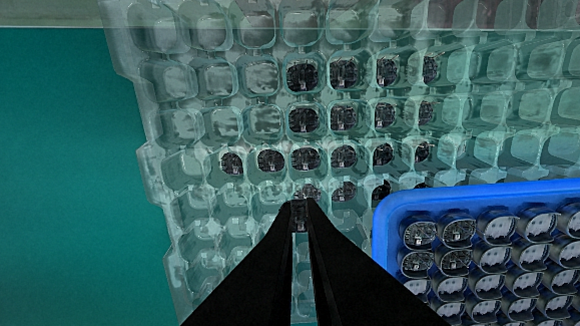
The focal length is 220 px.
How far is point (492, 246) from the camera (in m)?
0.169
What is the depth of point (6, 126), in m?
0.180
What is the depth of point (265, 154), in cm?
18.6
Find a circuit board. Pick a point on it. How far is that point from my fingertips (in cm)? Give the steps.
Where the fingertips would meet: at (299, 212), depth ~ 11.4 cm
Circuit board: at (298, 115), depth ~ 17.8 cm
Forward = object depth - fingertip depth = 17.8 - 11.4 = 6.4 cm
Right of the fingertips ~ 0.0 cm
Down from the fingertips ~ -5.6 cm
Total distance = sqrt(forward**2 + right**2 + down**2) = sqrt(6.4**2 + 0.0**2 + (-5.6)**2) = 8.5 cm
